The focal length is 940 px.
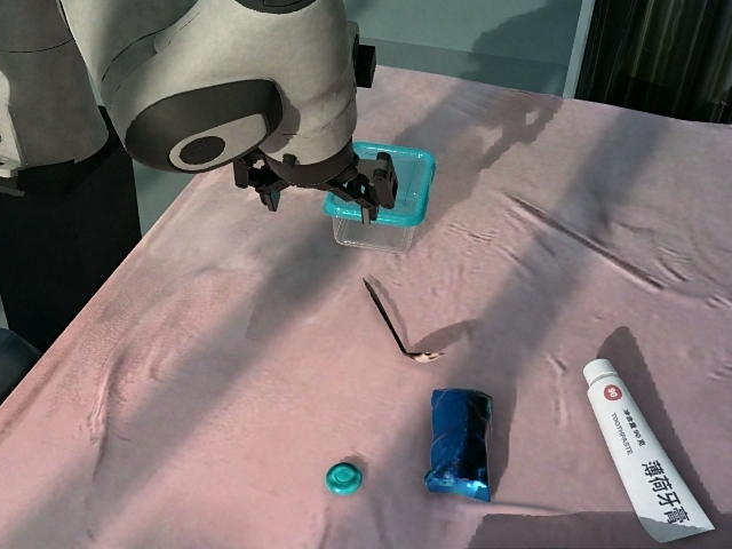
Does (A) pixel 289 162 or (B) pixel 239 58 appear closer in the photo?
(B) pixel 239 58

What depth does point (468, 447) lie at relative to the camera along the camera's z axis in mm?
787

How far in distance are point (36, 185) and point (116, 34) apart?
1.666ft

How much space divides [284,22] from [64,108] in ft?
1.862

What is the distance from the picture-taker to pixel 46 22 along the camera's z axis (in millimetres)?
1010

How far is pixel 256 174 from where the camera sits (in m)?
0.868

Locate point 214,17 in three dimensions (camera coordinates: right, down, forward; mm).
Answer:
(-96, -163, 598)

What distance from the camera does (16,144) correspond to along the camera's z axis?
1.070 m

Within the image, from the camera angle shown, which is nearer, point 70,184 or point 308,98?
point 308,98

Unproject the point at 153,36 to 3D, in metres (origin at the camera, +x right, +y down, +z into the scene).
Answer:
(-0.140, -0.158, 0.621)

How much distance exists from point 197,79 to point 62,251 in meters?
0.620

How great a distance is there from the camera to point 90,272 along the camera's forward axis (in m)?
1.188

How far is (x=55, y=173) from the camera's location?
3.544 ft

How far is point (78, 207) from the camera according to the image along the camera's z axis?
3.676ft

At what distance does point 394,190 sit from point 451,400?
0.194 m

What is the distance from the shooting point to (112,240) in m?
1.223

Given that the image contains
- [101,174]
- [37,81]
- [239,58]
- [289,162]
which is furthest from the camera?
[101,174]
